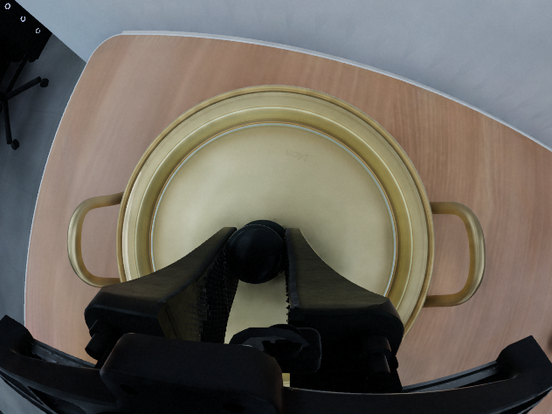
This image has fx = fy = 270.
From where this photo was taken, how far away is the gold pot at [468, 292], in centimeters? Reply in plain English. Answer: 10.0 cm, roughly.
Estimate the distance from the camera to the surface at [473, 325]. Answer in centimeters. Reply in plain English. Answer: I'd say 18.0 cm.
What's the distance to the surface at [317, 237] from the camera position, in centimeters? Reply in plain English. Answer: Around 12.4 cm.
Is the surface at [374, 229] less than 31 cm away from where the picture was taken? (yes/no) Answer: Yes
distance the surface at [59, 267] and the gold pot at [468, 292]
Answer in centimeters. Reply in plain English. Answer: I'd say 32.5 cm.
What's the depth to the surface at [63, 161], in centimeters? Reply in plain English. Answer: It's 21.7 cm away.
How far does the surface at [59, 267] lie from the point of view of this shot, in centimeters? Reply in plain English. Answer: Close to 20.8 cm.
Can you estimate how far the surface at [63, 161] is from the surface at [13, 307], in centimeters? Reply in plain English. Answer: 166.1 cm
